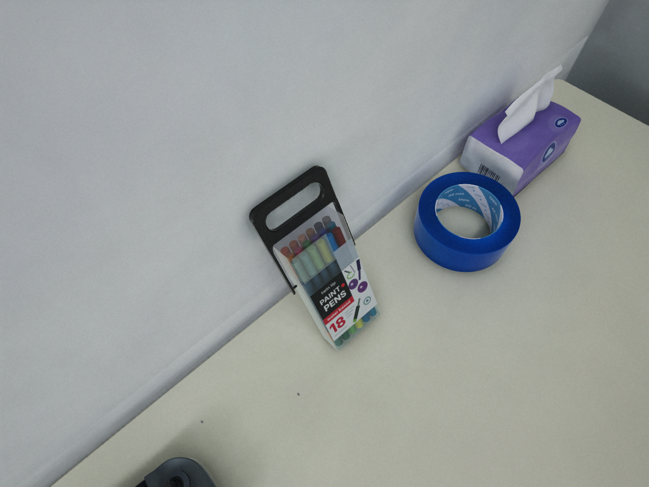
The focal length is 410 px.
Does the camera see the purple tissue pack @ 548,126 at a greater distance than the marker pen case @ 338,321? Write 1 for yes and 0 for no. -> 1
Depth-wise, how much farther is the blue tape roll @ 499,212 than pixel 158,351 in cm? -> Approx. 9.7 centimetres.
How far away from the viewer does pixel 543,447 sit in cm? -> Approx. 40.6 centimetres.
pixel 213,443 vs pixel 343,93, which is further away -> Pixel 213,443.
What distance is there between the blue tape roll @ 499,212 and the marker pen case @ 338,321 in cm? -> Approx. 24.0 centimetres.
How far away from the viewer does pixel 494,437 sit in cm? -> Approx. 41.4 centimetres.
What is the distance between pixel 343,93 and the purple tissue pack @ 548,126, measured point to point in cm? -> Approx. 33.2 centimetres.
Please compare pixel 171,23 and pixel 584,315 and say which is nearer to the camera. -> Pixel 171,23.
